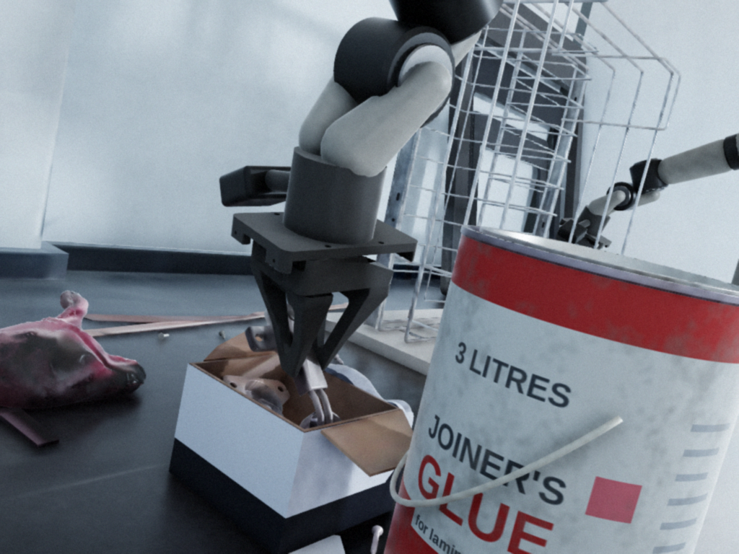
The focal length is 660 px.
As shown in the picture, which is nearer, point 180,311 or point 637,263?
point 637,263

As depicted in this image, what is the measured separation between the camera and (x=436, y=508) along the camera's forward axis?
0.30m

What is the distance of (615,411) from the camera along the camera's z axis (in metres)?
0.26

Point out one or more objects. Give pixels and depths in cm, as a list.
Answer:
- wire rack [386, 337]: 90.6 cm
- long thin offcut [198, 322]: 82.5 cm
- dark purplish offcut [14, 418]: 47.9 cm

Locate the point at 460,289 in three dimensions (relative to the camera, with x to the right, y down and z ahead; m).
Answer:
(0.042, 0.006, 0.306)

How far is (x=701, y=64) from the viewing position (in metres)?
1.80

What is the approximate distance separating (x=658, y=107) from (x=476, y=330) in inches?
72.04

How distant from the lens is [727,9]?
1763 mm

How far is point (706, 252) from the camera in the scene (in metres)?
1.78

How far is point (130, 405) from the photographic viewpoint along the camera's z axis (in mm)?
553

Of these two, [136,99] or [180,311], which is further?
[136,99]

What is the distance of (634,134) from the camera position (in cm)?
191.1

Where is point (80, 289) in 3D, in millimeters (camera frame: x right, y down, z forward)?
(-381, 17, 870)

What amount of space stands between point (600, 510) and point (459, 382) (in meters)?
0.08

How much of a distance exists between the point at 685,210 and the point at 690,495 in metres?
1.73

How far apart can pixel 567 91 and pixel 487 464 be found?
194.8 cm

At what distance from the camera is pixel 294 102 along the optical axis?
1.22 m
